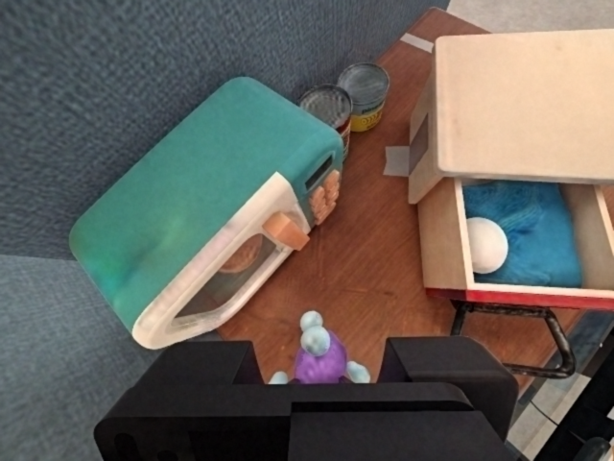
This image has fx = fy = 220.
Work out how far pixel (493,81) is from the camera's viewpoint. [mm]

195

Work out how far the wooden drawer box located at (478,84) is from the camera's viewpoint. [mm]

196

Work out how far pixel (228,148) is from the camera's viewpoint. [mm]

156

Work out how far pixel (503,10) is from the camera's viewpoint. [mm]

1115

Work out how far pixel (396,68) is from the camera's viewpoint. [mm]

332

Work out how far the teal toy microwave located at (264,158) is from the camera's viewpoint. [mm]

151

When you look at this picture and think about how far things are from the camera, which would you say is nearer, the grey tape located at (412,154) or pixel (215,371)?

pixel (215,371)

What's the depth to pixel (142,234)? [mm]

146

